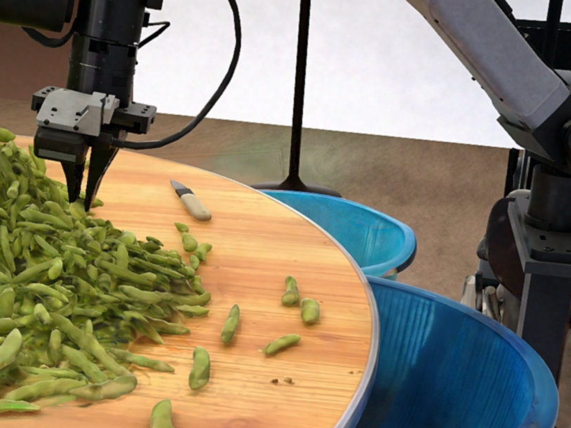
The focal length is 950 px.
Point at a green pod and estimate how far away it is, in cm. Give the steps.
Position in the image: (134, 277)
Edge pixels: (100, 263), (151, 286)
Size in pixels = sqrt((151 - 100)^2 + (286 - 263)^2) = 56 px
Actual size: about 4.6 cm
Depth = focal length * actual size / size in pixels = 950 * 4.6 / 56 = 78.0 cm
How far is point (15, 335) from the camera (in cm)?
68.0
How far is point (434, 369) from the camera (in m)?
0.97
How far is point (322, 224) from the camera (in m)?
1.62
